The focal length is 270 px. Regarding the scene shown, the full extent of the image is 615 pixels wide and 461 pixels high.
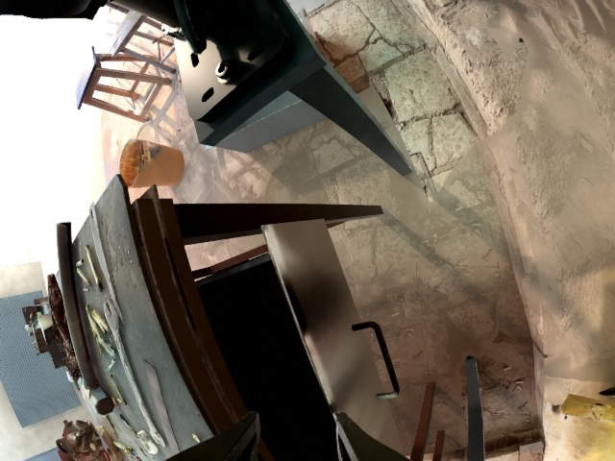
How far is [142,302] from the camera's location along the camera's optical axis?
0.205 meters

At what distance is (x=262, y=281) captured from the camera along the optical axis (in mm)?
407

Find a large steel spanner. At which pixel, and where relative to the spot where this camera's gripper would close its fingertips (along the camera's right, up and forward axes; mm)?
(111,323), offset (-213, 2, 112)

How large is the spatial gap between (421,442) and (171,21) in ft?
3.570

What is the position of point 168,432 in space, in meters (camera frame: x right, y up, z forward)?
(-0.161, -0.234, 0.227)

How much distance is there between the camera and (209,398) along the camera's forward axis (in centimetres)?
19.6

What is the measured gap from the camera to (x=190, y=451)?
6.9 cm

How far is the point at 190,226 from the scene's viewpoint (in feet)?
0.828

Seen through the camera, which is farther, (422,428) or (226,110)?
(422,428)

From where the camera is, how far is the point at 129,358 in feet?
0.800

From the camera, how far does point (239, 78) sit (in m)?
0.118

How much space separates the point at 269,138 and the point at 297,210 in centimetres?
87.6

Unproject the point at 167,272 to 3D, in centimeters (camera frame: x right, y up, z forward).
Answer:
(-11.9, -3.6, 21.1)

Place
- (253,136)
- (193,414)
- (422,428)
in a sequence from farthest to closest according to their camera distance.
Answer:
(253,136)
(422,428)
(193,414)

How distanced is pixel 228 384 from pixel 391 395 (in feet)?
0.676

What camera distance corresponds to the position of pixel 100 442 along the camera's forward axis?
43.1 centimetres

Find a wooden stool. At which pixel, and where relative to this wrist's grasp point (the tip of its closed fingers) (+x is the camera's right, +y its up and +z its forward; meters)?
(94,67), offset (-1.312, 1.114, 0.984)

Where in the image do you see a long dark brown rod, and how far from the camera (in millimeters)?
[102, 396], 309 millimeters

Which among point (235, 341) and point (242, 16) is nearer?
point (242, 16)

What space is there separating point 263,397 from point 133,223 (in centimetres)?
39.3

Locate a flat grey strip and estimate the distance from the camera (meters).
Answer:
(158, 400), 0.221 meters
